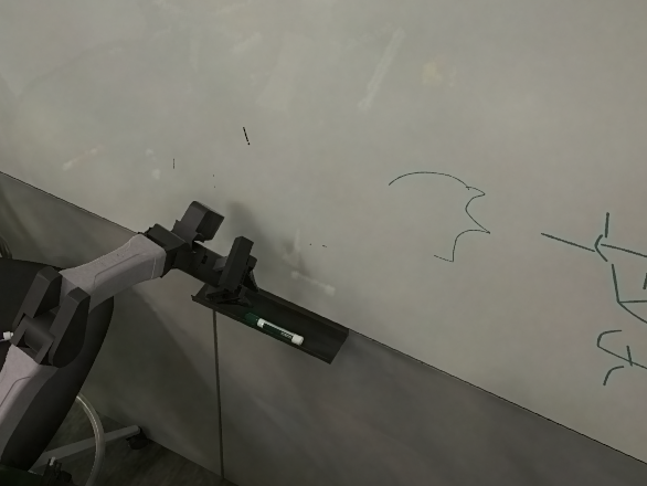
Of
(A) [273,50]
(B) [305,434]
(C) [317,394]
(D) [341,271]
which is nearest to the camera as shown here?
(A) [273,50]

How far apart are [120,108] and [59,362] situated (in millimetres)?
497

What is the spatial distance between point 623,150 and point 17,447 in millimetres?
1206

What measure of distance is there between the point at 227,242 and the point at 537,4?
824mm

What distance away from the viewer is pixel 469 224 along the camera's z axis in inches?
54.71

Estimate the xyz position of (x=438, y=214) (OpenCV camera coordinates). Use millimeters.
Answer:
(180, -44, 1406)

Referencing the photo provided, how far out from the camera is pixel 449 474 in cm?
191.1

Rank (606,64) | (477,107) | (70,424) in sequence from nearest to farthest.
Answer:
(606,64) → (477,107) → (70,424)

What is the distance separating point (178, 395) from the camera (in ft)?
7.461

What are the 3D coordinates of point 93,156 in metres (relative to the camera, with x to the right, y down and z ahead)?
(-0.448, -0.169, 1.740)

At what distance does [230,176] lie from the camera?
1.584 meters

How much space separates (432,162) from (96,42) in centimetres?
61.3

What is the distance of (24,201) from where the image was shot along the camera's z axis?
6.500 ft

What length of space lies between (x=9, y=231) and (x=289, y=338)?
2.676ft

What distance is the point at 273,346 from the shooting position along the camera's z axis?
189.9cm

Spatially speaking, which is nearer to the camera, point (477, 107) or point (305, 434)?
point (477, 107)

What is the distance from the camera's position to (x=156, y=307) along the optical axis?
2023 mm

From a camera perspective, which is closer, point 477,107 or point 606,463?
point 477,107

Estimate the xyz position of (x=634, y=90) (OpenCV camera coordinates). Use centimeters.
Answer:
(38.1, -18.7, 110.5)

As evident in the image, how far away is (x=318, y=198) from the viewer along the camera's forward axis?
1513 millimetres

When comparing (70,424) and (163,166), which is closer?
(163,166)

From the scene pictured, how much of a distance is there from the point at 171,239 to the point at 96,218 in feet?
1.490

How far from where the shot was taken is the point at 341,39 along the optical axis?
49.70 inches
